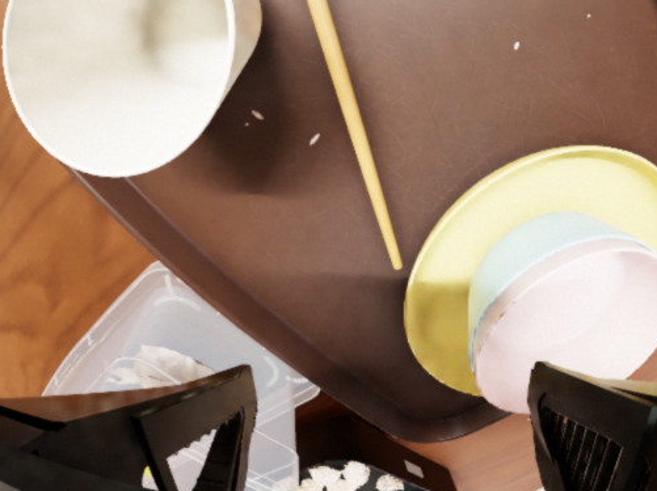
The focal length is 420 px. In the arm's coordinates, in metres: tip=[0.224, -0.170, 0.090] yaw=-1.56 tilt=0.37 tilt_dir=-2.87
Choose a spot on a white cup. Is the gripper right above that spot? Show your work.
White cup: at (143, 33)
Going straight down, the gripper lands at: (370, 196)
Error right in the picture ≈ -0.099 m
Error up in the picture ≈ 0.091 m
Picture right, in the arm's axes = (cos(yaw), sin(yaw)) = (cos(-1.56), sin(-1.56)) = (0.011, -1.000)
Picture up, in the arm's axes = (-sin(yaw), cos(yaw)) = (1.000, 0.011)
Move = error right × picture right + error up × picture up = -0.099 × (0.011, -1.000) + 0.091 × (1.000, 0.011) = (0.090, 0.100) m
Goal = tip + move = (0.224, -0.170) + (0.090, 0.100) = (0.314, -0.070) m
Distance to move = √(0.090² + 0.100²) = 0.135 m
Lined up (within 0.02 m)? 0.135 ≥ 0.02, so no
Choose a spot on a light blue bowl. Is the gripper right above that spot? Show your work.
Light blue bowl: at (542, 229)
Going straight down, the gripper lands at: (370, 196)
Error right in the picture ≈ 0.081 m
Error up in the picture ≈ -0.008 m
Picture right, in the arm's axes = (cos(yaw), sin(yaw)) = (cos(-1.56), sin(-1.56)) = (0.011, -1.000)
Picture up, in the arm's axes = (-sin(yaw), cos(yaw)) = (1.000, 0.011)
Move = error right × picture right + error up × picture up = 0.081 × (0.011, -1.000) + (-0.008) × (1.000, 0.011) = (-0.007, -0.081) m
Goal = tip + move = (0.224, -0.170) + (-0.007, -0.081) = (0.217, -0.251) m
Distance to move = √((-0.007)² + (-0.081)²) = 0.081 m
Lined up (within 0.02 m)? 0.081 ≥ 0.02, so no
